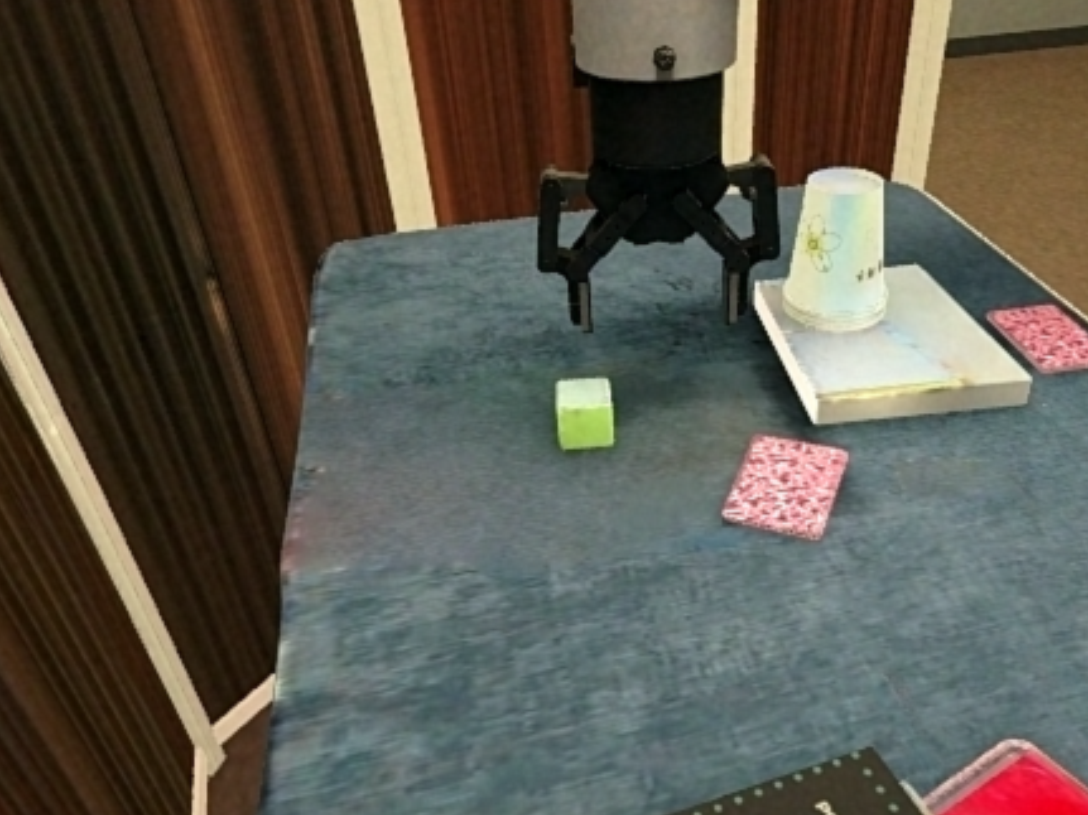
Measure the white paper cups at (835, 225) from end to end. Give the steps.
Actual size ≈ 10.9 cm
Edge pixels: (835, 169), (835, 314)
Size in pixels = 314 − 169 = 145 px
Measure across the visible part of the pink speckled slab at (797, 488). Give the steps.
Actual size ≈ 6.2 cm
Edge pixels: (740, 469), (833, 500)
Size in pixels = √((833 − 740)² + (500 − 469)²) = 98 px
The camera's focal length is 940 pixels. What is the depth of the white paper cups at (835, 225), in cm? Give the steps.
Distance from the camera = focal length × actual size ÷ size in pixels = 940 × 10.9 ÷ 145 = 70.7 cm
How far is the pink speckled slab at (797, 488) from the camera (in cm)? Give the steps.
Distance from the camera = focal length × actual size ÷ size in pixels = 940 × 6.2 ÷ 98 = 59.5 cm
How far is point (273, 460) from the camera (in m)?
1.241
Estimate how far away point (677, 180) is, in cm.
54.1
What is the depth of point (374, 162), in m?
1.239
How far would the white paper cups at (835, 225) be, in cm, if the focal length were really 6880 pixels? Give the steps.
Distance from the camera = focal length × actual size ÷ size in pixels = 6880 × 10.9 ÷ 145 = 517.2 cm
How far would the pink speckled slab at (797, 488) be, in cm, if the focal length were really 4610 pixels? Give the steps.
Distance from the camera = focal length × actual size ÷ size in pixels = 4610 × 6.2 ÷ 98 = 291.7 cm
